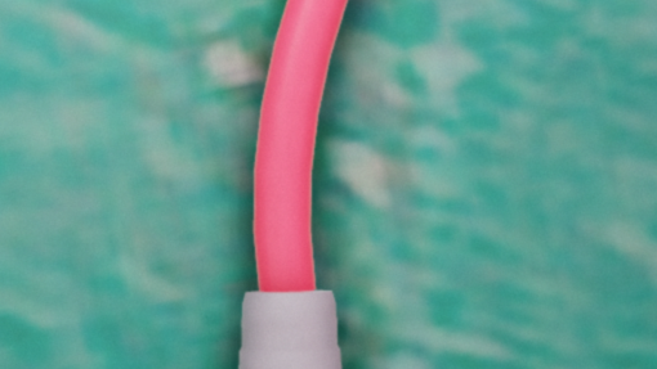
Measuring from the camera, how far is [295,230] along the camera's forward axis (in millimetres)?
80

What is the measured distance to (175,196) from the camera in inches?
3.35

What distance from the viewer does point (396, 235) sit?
3.37 inches

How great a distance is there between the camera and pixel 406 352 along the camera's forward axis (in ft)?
0.280

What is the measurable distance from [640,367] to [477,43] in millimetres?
25

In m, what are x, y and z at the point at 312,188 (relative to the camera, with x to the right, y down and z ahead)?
(-0.001, 0.000, 0.086)

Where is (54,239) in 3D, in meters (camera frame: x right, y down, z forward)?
(-0.019, 0.004, 0.084)

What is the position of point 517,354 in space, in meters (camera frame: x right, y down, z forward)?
(0.013, 0.012, 0.086)

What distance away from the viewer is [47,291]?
0.084 meters

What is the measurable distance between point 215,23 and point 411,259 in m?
0.021

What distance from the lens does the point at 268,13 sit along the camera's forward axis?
0.086 m

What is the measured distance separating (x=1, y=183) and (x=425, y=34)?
31 mm

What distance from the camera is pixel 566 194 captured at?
0.283 ft

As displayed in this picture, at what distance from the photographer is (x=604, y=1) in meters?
0.087

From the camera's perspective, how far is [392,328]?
85 mm

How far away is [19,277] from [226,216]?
1.5 cm

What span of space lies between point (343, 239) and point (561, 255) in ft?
0.049
